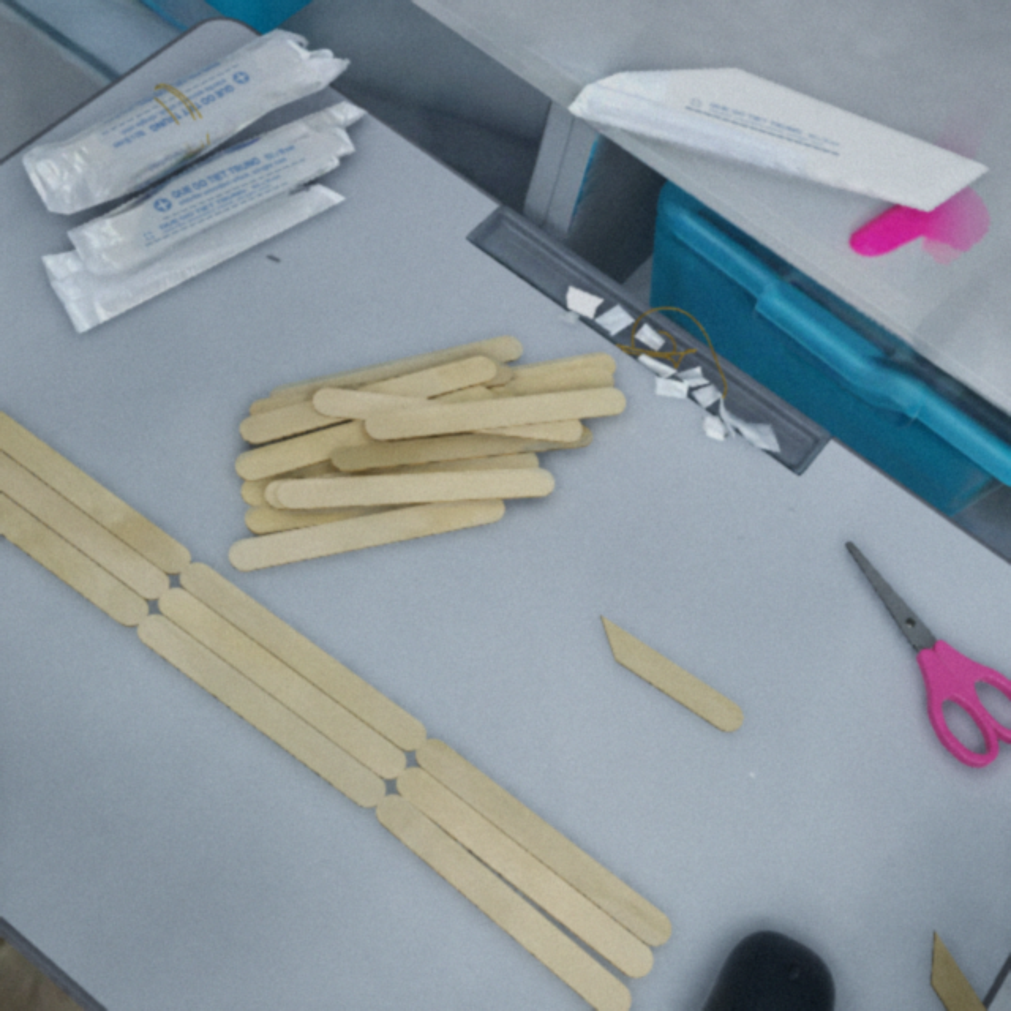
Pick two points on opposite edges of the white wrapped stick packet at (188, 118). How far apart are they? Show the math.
Real span ≈ 4.5 cm
Endpoints: (170, 82), (206, 153)
Span in the image = √((206 − 170)² + (153 − 82)²) = 80 px
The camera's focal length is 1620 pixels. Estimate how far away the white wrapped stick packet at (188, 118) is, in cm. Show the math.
Distance from the camera = focal length × real span / span in the image = 1620 × 4.5 / 80 = 91.1 cm
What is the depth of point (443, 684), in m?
0.82
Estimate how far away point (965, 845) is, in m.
0.82
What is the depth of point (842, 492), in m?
0.92
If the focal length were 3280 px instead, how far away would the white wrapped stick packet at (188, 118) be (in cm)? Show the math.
Distance from the camera = focal length × real span / span in the image = 3280 × 4.5 / 80 = 184.5 cm
